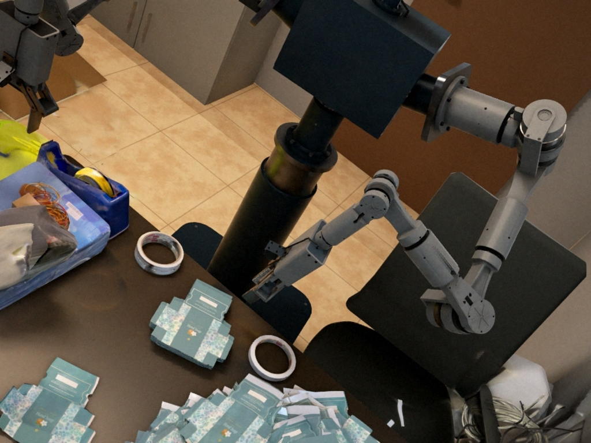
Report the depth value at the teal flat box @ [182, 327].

Approx. 108.6 centimeters

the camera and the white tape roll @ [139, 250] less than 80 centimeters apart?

No

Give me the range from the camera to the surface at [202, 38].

Approx. 284.3 centimeters

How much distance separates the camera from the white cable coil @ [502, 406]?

Approx. 161.9 centimeters

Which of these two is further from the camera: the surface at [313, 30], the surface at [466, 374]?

The surface at [466, 374]

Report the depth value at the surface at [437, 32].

Approx. 120.7 centimeters

